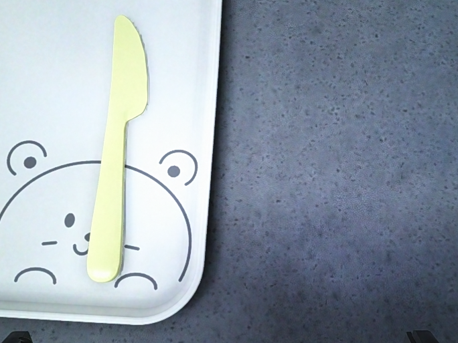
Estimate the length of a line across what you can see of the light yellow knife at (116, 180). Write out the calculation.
Physical span ≈ 15.9 cm
Edge pixels: (105, 282), (135, 27)
Span in the image = √((135 - 105)² + (282 - 27)²) = 257 px
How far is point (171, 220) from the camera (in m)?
0.251
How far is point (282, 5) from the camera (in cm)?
28.8
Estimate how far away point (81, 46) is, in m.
0.279
